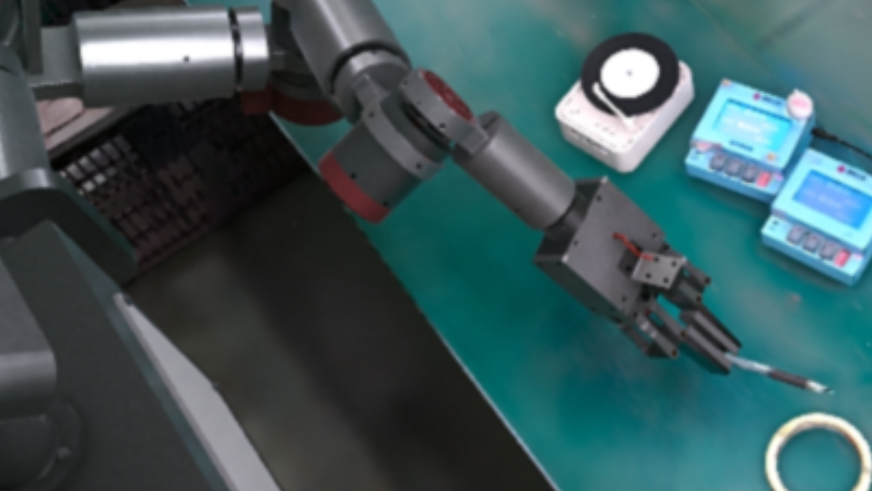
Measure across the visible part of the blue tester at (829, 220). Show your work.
Actual span ≈ 10.6 cm
Edge pixels: (809, 265), (855, 167)
Apparent span = sqrt((855 - 809)^2 + (265 - 167)^2) = 108 px
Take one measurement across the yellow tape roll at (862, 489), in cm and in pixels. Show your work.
Actual span ≈ 9.3 cm
Edge pixels: (766, 466), (871, 466)
Apparent span = 871 - 766 = 105 px
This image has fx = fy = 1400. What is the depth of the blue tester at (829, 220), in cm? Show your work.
Distance from the camera = focal length * actual span / apparent span = 1400 * 10.6 / 108 = 137.4 cm
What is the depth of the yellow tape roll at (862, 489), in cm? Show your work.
Distance from the camera = focal length * actual span / apparent span = 1400 * 9.3 / 105 = 124.0 cm
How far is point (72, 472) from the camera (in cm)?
79.5
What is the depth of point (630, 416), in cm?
133.1
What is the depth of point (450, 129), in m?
1.019
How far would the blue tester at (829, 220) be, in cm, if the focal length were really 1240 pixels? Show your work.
Distance from the camera = focal length * actual span / apparent span = 1240 * 10.6 / 108 = 121.7 cm
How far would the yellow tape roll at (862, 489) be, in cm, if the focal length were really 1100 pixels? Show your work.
Distance from the camera = focal length * actual span / apparent span = 1100 * 9.3 / 105 = 97.4 cm
